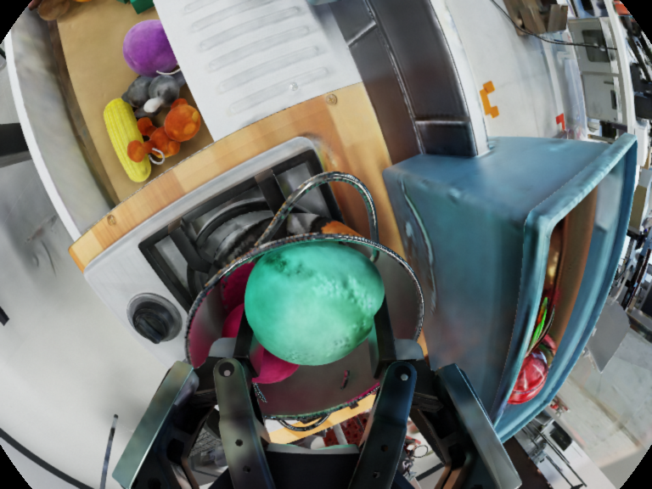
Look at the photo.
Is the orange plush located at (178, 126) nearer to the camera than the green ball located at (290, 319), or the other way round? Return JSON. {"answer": "green ball"}
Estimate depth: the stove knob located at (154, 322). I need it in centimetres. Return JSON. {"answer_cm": 16.7}
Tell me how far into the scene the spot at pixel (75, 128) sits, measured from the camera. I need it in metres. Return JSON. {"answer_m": 0.176}
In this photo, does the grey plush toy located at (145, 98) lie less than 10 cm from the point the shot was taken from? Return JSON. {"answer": false}
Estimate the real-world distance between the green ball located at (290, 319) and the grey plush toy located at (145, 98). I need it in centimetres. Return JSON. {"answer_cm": 24.5}
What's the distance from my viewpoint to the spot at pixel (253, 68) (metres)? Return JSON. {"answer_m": 0.150}
